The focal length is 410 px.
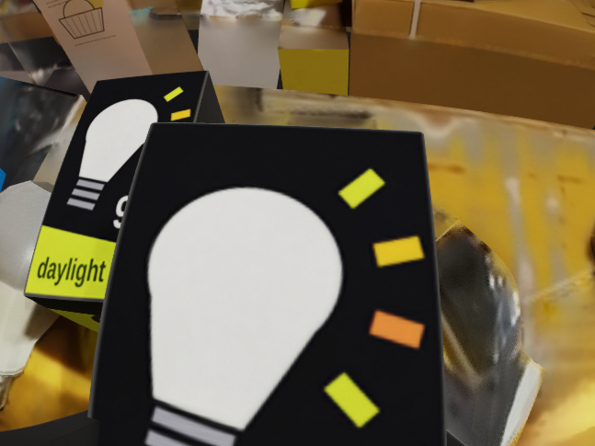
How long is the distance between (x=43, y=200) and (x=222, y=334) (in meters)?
0.13

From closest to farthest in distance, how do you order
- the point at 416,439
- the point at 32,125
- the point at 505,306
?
the point at 416,439
the point at 505,306
the point at 32,125

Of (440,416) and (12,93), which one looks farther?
(12,93)

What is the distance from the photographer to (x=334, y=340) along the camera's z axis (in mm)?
63

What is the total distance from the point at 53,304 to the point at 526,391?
17.9cm

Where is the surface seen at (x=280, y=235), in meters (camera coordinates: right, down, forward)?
(-0.003, 0.002, 0.071)

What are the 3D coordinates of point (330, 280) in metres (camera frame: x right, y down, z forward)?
(0.005, 0.010, 0.067)

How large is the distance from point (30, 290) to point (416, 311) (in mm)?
132

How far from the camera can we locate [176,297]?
0.224 ft

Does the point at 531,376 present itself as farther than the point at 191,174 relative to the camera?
Yes

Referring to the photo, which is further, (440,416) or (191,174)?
(191,174)

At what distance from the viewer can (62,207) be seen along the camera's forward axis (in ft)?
0.46

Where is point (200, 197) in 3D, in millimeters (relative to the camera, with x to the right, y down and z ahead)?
(-19, -5, 77)

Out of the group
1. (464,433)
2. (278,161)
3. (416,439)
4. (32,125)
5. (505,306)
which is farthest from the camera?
(32,125)

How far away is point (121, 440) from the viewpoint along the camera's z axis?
0.06 meters

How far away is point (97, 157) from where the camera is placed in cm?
14.9

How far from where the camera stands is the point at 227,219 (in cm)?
7.4

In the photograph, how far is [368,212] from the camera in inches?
2.82

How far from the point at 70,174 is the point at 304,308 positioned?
127 millimetres

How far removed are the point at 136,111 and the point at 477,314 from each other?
0.524 feet

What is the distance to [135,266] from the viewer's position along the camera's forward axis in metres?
0.07

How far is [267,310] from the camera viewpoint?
0.07m

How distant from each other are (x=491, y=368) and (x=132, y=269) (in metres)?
0.13
